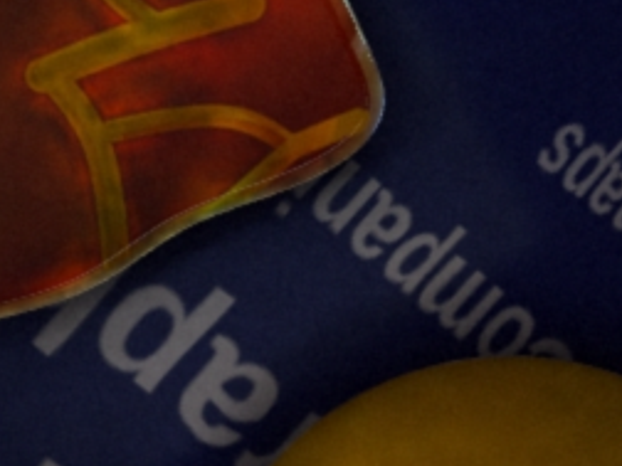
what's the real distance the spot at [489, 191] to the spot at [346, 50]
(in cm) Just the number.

2.8

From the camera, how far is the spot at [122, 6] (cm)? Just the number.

13.5

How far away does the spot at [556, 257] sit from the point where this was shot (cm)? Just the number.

15.7

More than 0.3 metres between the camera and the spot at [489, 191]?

no

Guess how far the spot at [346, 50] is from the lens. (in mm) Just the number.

138

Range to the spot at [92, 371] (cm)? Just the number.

15.6

